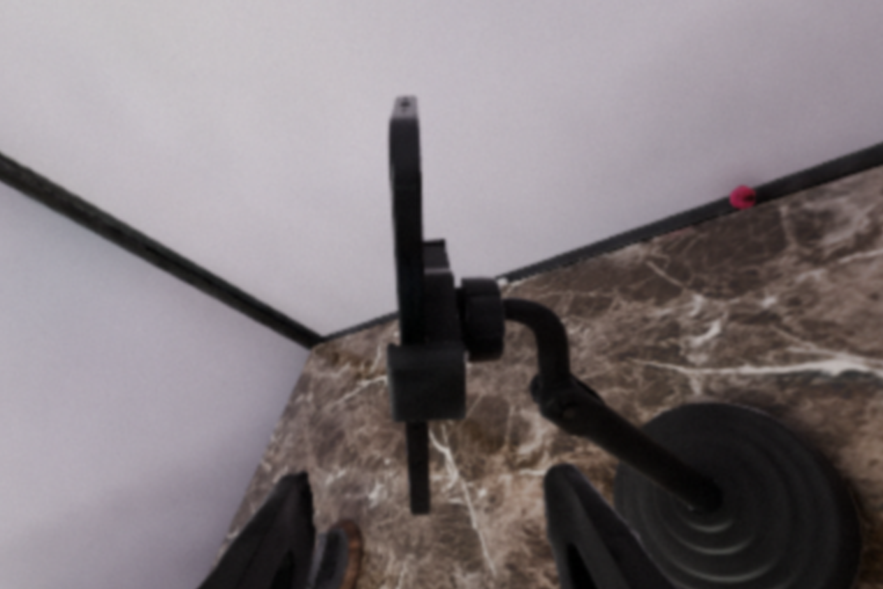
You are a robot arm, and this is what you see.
Query: Left or right: which way must the jaws travel to line up with the tall black phone stand at (x=784, y=515)?
Result: right
Query: In the wrist-mounted camera's picture, how far above or below the tool's aim does the black phone at (x=409, y=258) appear? Report lengths in cm. Roughly is fine. Write numbers in words.
Result: four centimetres up
Query: Please report the distance between the fingertips and the surface at (x=626, y=325). Report lengths in cm. Roughly is fine. Write numbers in words.
Result: thirty-one centimetres
Query: In the image seen by the wrist camera, must the arm shift upward or downward to aim at the tall black phone stand at (x=784, y=515)?
Result: down
Query: Report the distance the tall black phone stand at (x=784, y=515) lies ahead of the fingertips along the gripper's heading. Report lengths in cm. Roughly is fine. Write numbers in words.
Result: six centimetres
Query: How much approach distance remains between the fingertips and the black phone at (x=409, y=258)? Report lengths in cm. Roughly is fine. Write numbers in words.
Result: four centimetres
Query: Left or right: where is the surface at (x=575, y=297) relative to the jaws?
Result: right
